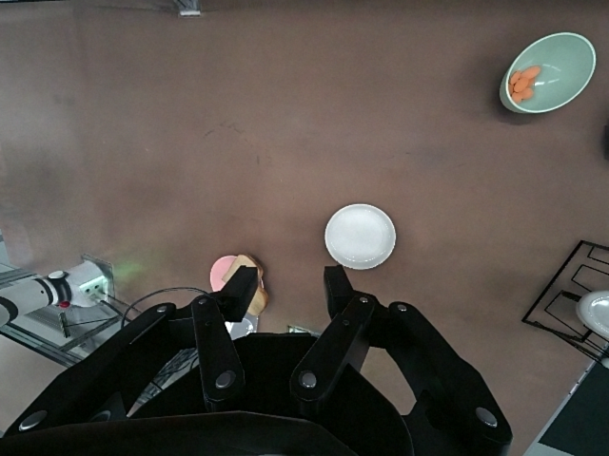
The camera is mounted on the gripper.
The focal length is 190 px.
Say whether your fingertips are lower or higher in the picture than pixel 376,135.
Lower
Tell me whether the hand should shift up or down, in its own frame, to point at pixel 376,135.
Up
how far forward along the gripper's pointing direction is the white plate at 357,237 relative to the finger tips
347 millimeters
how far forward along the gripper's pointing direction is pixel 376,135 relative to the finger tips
339 millimeters
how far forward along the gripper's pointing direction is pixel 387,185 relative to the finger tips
332 millimeters
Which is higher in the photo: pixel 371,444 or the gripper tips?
The gripper tips
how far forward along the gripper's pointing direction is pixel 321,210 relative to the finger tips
374 millimeters
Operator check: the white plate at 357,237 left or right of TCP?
Right
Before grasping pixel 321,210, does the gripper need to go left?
No
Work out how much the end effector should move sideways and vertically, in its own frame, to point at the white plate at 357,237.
Right 162 millimeters, then down 61 millimeters
